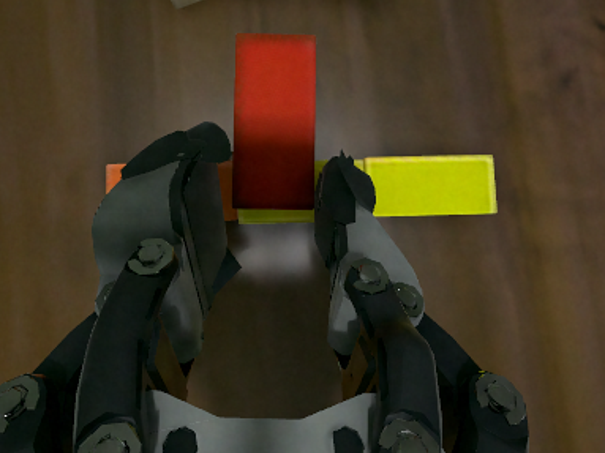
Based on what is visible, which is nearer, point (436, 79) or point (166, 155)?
point (166, 155)

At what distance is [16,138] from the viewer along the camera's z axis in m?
0.172

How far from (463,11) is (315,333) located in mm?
184

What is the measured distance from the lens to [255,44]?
11.9cm

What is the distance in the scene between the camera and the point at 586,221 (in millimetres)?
198

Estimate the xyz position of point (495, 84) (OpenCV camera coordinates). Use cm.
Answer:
(10.1, -7.7, 18.8)

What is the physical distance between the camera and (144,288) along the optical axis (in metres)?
0.070

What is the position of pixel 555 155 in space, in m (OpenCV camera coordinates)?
(0.131, -0.040, 0.194)

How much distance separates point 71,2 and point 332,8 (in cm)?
13.6

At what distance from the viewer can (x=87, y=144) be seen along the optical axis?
0.175 m

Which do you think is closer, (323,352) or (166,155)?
(166,155)

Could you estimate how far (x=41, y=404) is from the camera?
7.1 centimetres

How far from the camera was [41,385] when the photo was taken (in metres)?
0.072

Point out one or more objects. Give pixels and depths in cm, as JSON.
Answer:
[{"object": "long yellow block", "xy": [439, 194], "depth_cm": 17.6}, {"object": "red block", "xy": [285, 112], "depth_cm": 12.3}]

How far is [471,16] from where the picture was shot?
184 millimetres

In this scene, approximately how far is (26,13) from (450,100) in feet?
0.739

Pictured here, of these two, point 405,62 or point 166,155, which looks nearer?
point 166,155

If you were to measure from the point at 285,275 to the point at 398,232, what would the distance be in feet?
0.200
